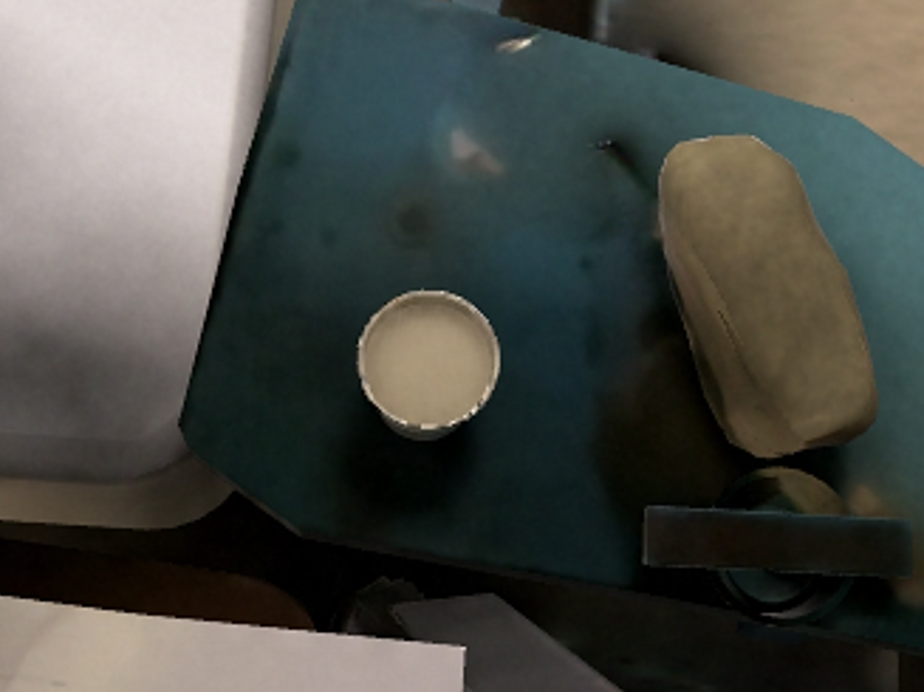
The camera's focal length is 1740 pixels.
The tan lumpy block sits 31.0 inches from the camera.
The width of the tan lumpy block is 3.3 inches.
The object referred to as the tan lumpy block is roughly 5.9 inches long.
The image puts the dark flat bar at a depth of 31.0 inches.
